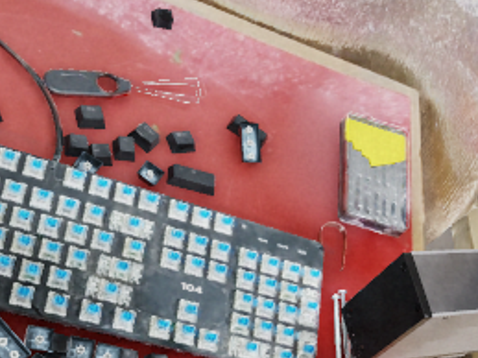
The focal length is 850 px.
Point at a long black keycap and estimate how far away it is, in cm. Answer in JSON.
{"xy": [203, 178], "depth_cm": 72.1}
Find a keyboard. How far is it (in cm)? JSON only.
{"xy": [71, 264], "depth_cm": 61.6}
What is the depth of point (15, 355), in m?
0.57
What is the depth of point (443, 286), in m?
0.52
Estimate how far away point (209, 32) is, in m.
0.81
